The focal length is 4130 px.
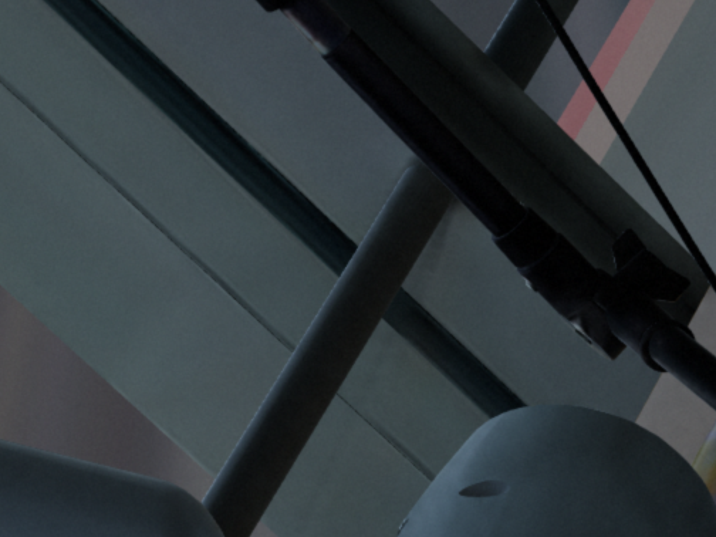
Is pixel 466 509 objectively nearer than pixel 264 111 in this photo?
Yes

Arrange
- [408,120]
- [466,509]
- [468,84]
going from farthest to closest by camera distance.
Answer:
[468,84]
[408,120]
[466,509]

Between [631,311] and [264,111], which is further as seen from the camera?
[264,111]

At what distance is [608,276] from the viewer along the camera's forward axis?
1.864 m

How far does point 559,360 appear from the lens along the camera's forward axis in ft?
8.727

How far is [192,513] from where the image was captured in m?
1.339

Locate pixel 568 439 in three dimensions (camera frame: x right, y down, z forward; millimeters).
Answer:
(69, 56, 1356)

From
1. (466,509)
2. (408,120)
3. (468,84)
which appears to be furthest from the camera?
(468,84)

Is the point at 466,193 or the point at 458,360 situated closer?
the point at 466,193

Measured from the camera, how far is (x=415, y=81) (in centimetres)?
252.6

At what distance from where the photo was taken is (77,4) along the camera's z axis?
260.8 centimetres

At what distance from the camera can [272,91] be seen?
101.72 inches

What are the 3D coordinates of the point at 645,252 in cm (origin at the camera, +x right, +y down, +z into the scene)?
(13.0, -0.7, 187.3)

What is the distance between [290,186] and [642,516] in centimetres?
132.7

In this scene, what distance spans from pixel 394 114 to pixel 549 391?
0.881 metres

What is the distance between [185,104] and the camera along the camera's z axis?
263.5cm

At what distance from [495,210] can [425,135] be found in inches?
1.86

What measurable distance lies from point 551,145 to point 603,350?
721 millimetres

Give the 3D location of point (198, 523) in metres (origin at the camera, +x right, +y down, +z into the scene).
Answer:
(-0.052, 0.082, 1.337)

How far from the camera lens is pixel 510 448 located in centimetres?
135.7

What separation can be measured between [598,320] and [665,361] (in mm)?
55

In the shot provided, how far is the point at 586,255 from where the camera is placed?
101.21 inches
